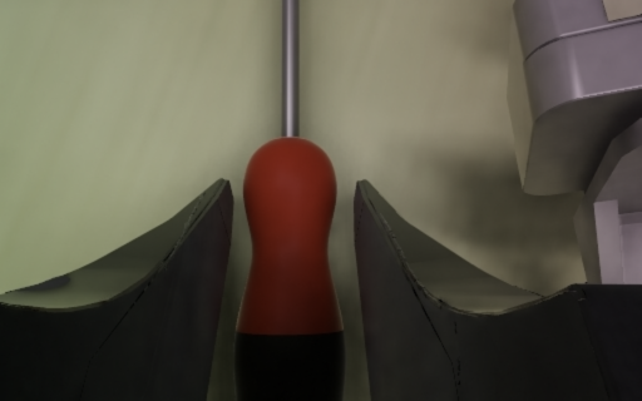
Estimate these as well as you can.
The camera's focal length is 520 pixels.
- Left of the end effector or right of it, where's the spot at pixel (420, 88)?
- right
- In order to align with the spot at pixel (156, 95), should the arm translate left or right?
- left
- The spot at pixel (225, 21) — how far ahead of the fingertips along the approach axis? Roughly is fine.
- 0.05 m
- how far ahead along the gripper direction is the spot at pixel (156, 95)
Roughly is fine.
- 0.03 m
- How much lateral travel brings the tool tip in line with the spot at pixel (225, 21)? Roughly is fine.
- left 0.02 m
